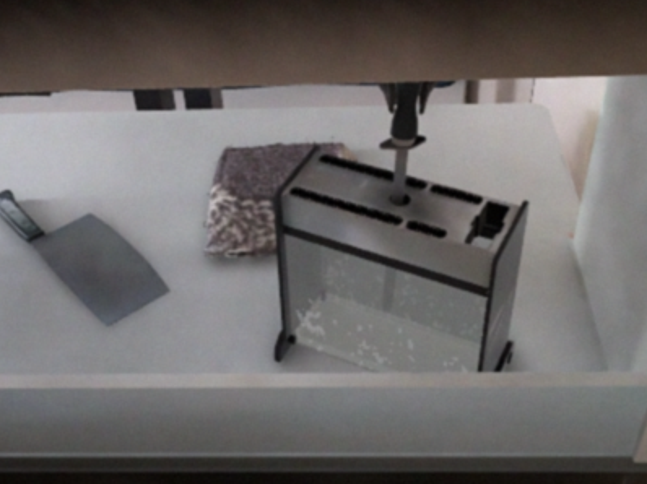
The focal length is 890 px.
Q: What distance is the honing steel at [405, 101] from the camera at?
[A] 8.9 cm
[B] 35.2 cm
[C] 17.7 cm
[D] 69.8 cm
A: D
Q: Is the cleaver at [77, 262] in excess of 200 cm from the lens?
[A] No
[B] Yes
A: A
Q: Let me know whether pixel [399, 203] is farther from the camera than 180 cm.
[A] No
[B] Yes
A: A
Q: Along the viewing direction, how far away is pixel [462, 91]?
[A] 154.9 cm
[B] 224.6 cm
A: B
Q: Work out which of pixel [386, 473] and pixel [338, 86] is closer to the camera.
[A] pixel [338, 86]
[B] pixel [386, 473]
A: B
Q: How far off is pixel [377, 210] from whoever took this picture?
[A] 119.6 cm
[B] 75.6 cm
[C] 30.2 cm
[D] 47.8 cm
A: B
Q: Taking depth into account, what's the distance between the cleaver at [77, 262] and pixel [384, 254]?
[A] 42.1 cm
[B] 77.3 cm
[C] 260.6 cm
[D] 141.9 cm
A: A
Q: I need to know which of pixel [236, 194] and pixel [384, 254] is farther from the camera.
[A] pixel [384, 254]
[B] pixel [236, 194]
A: B
